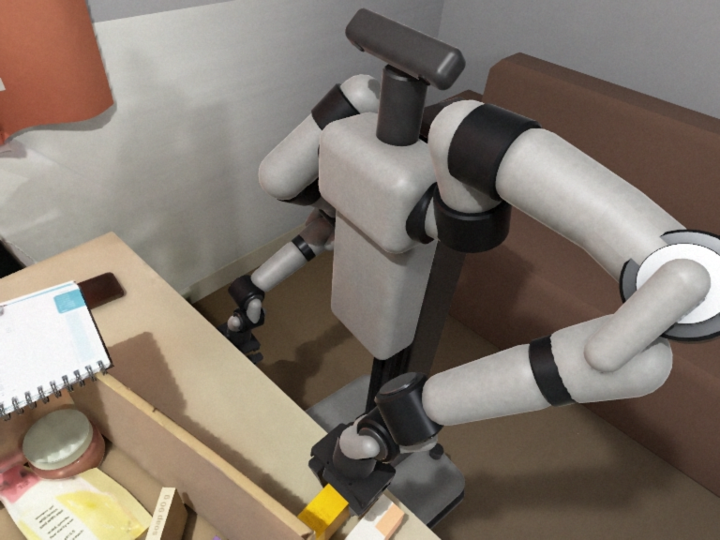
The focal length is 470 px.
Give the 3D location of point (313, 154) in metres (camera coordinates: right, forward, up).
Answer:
(-0.074, 0.754, 0.185)

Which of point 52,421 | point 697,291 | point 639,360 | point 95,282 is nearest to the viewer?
point 697,291

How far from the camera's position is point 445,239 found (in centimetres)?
59.8

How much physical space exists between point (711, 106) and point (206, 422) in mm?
1989

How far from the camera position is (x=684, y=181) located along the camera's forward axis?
168.1cm

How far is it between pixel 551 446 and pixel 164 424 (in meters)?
1.51

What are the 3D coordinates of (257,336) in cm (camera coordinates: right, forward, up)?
(-41.7, 191.9, -26.8)

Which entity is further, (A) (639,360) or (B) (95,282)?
(B) (95,282)

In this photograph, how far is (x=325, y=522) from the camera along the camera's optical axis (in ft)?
2.10

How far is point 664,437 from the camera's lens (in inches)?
62.34

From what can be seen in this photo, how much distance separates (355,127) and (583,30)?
1.70 metres

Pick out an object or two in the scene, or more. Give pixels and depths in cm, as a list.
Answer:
- white spiral notebook (36, 363): 56.6 cm
- beige slim box (169, 525): 60.3 cm
- lidded jar (84, 464): 68.8 cm

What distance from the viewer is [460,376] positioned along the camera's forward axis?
1.533ft

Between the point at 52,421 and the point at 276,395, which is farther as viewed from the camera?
the point at 276,395

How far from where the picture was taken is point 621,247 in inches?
15.50

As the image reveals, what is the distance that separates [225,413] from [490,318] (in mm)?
1311

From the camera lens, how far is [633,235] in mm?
388

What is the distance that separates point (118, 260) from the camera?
106.1cm
